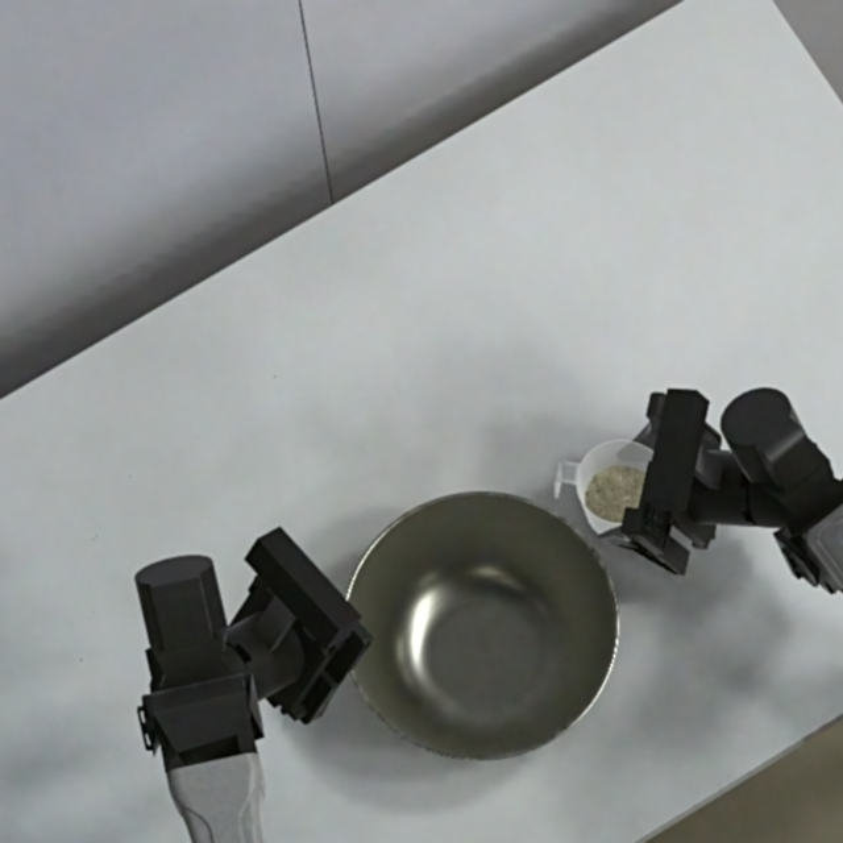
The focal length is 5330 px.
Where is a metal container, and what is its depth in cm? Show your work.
Location: (535, 610)
Edges: (476, 491), (490, 759)
Apparent size = √((490 − 476)² + (759 − 491)²) = 268 px
Physical size ≈ 21.0 cm
Depth = focal length × physical size ÷ apparent size = 5330 × 21.0 ÷ 268 = 417.6 cm
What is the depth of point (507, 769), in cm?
418.4
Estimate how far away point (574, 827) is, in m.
4.171
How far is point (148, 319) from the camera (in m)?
4.287
